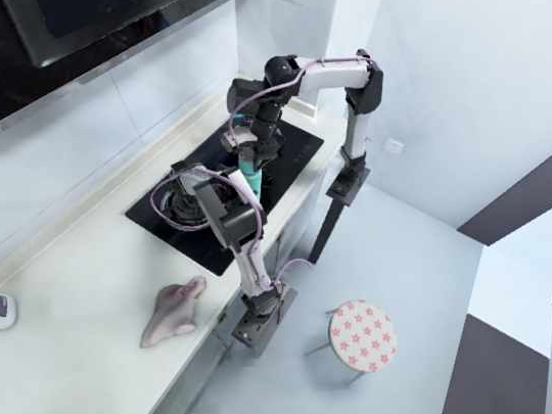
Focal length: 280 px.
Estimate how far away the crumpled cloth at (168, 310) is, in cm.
79.7
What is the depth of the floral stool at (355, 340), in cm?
108.8
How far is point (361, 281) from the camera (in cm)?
176.3
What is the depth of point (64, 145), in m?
0.802
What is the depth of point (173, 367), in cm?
75.8
